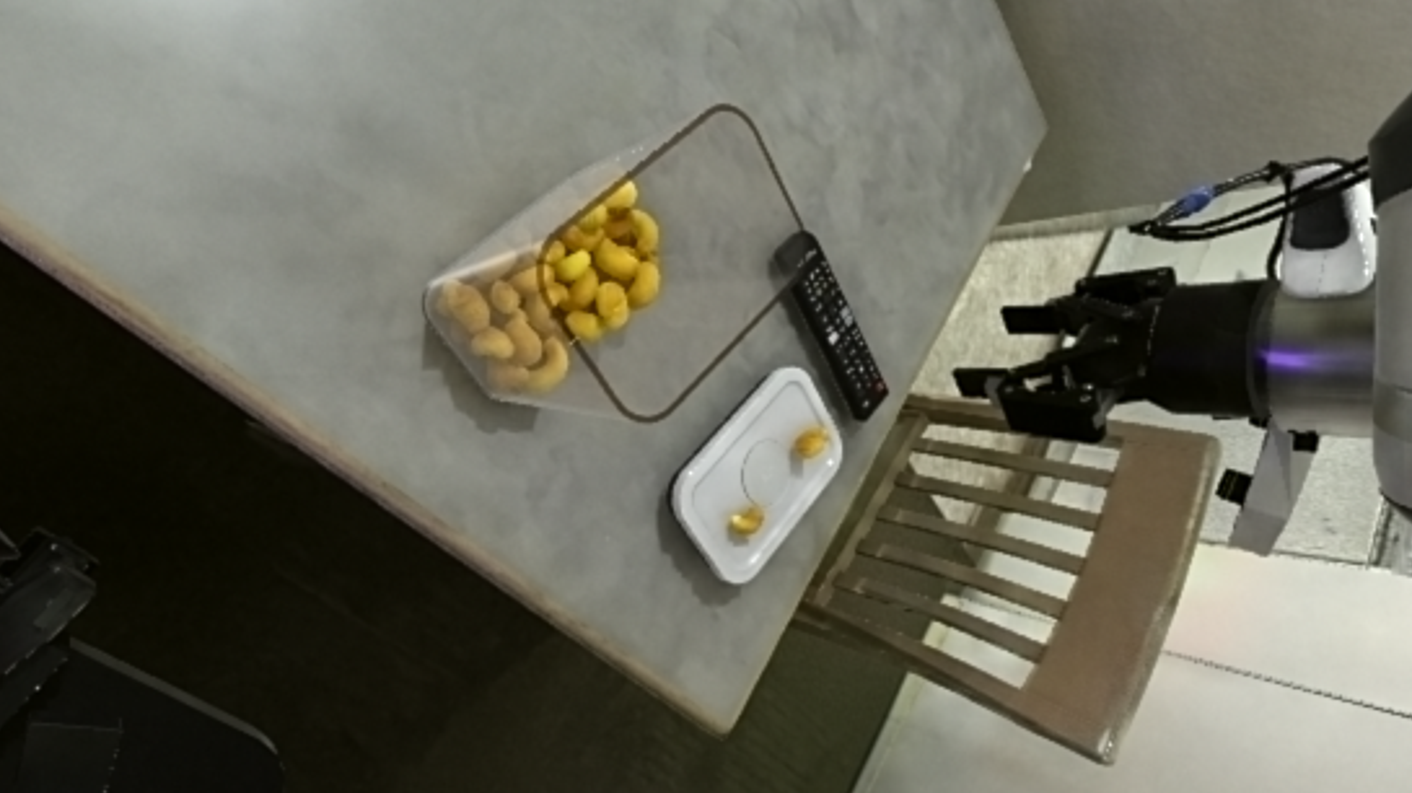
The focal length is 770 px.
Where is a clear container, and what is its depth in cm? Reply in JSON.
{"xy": [519, 353], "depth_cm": 38.7}
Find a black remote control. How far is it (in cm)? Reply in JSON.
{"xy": [840, 353], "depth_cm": 64.5}
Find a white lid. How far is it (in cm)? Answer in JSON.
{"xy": [755, 449], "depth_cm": 58.1}
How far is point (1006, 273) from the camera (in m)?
2.271
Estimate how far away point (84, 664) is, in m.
0.386
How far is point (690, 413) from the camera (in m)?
0.579
